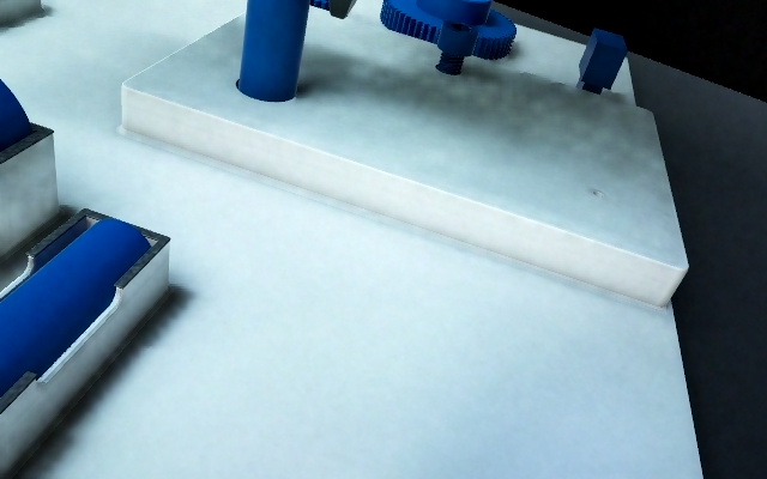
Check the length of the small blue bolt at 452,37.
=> 18 mm
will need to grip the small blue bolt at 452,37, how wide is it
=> 12 mm
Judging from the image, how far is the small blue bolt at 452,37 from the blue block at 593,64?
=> 71 mm
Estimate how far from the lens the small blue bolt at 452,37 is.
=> 220 mm
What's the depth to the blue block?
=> 259 mm
